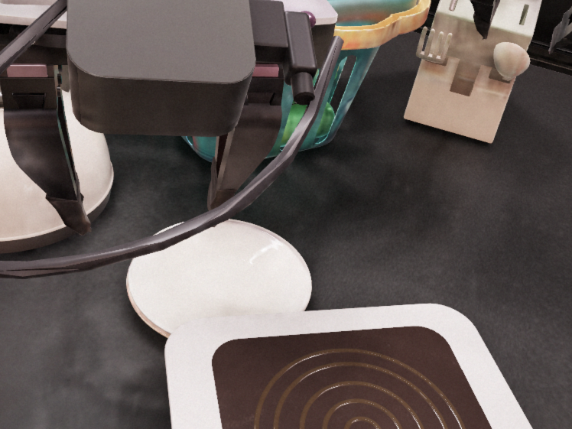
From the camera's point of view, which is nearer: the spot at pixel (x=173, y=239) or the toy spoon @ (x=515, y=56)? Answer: the spot at pixel (x=173, y=239)
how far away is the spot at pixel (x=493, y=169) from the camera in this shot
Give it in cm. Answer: 51.6 centimetres
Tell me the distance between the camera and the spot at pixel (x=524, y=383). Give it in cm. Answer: 34.7 centimetres
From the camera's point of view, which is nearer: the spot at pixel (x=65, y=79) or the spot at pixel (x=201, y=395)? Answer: the spot at pixel (x=201, y=395)
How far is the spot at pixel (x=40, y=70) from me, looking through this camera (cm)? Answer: 25.3 centimetres
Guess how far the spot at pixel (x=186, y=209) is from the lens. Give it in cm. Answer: 42.3 centimetres
